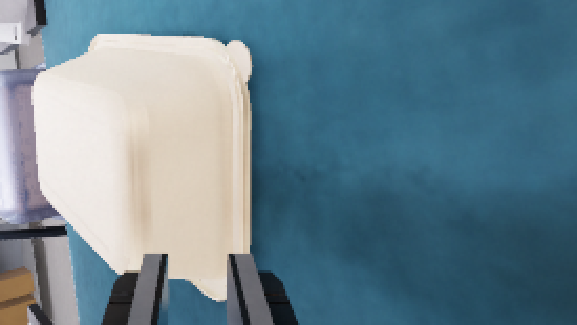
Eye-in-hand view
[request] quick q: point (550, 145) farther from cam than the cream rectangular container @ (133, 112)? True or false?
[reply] False
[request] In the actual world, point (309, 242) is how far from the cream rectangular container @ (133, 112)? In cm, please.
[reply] 8.6 cm
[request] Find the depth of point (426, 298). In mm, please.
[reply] 158 mm
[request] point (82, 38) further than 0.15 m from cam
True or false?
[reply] True
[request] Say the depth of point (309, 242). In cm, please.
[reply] 19.0 cm
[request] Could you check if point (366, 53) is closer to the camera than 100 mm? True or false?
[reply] False
